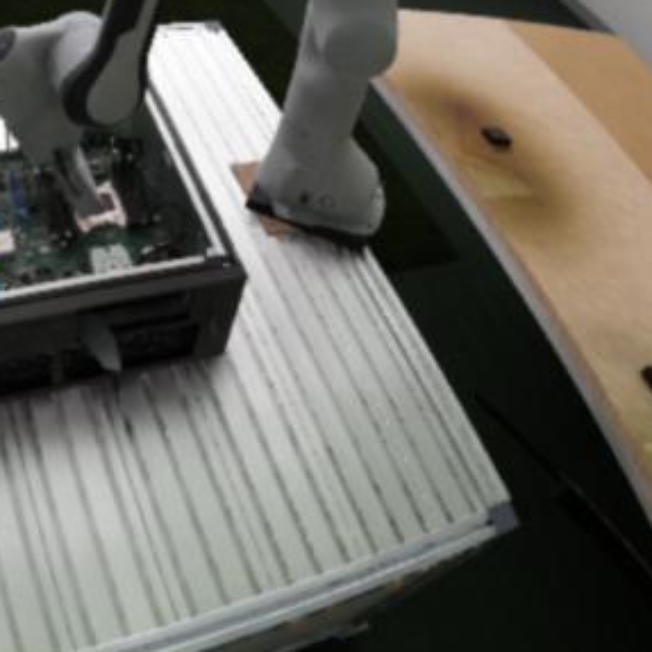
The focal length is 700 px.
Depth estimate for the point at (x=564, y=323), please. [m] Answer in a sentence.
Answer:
In camera coordinates, the point at (x=564, y=323) has a depth of 1.25 metres.
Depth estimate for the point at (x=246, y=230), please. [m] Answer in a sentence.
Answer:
In camera coordinates, the point at (x=246, y=230) has a depth of 1.09 metres.
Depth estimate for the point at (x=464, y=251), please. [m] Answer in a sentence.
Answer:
In camera coordinates, the point at (x=464, y=251) has a depth of 2.38 metres.
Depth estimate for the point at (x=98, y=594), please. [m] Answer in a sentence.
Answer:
In camera coordinates, the point at (x=98, y=594) has a depth of 0.70 metres.
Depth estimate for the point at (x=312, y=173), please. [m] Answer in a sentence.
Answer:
In camera coordinates, the point at (x=312, y=173) has a depth of 1.05 metres.
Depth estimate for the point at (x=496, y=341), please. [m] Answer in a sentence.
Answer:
In camera coordinates, the point at (x=496, y=341) has a depth of 2.17 metres.
